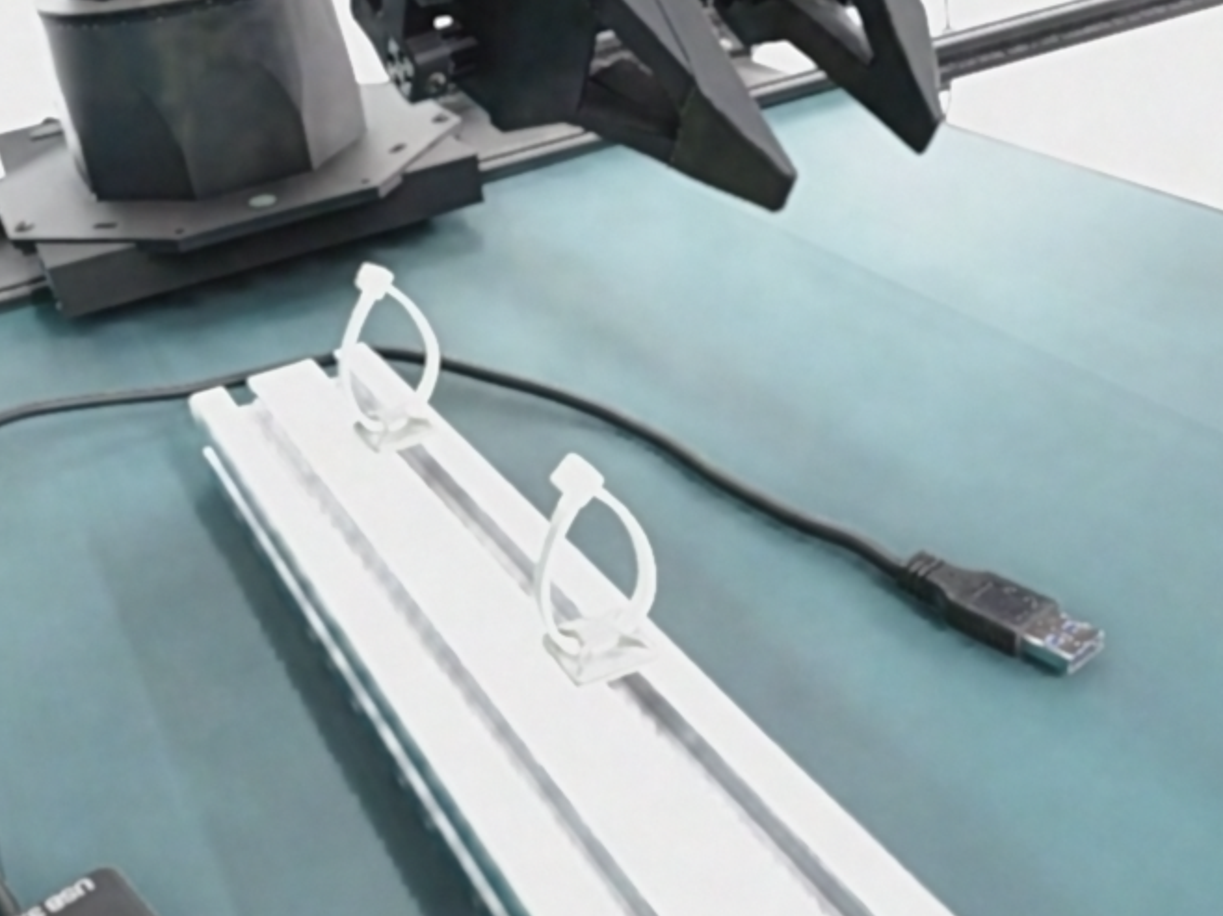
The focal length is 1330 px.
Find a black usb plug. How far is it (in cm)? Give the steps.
Location: (984, 615)
Edge pixels: (901, 563), (1089, 656)
Apparent span = √((1089 - 901)² + (656 - 563)²) = 210 px
Physical span ≈ 4.9 cm
Distance = focal length · physical span / apparent span = 1330 · 4.9 / 210 = 31.0 cm
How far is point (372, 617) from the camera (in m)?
0.304
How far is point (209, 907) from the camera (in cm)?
27.9
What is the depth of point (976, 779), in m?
0.278
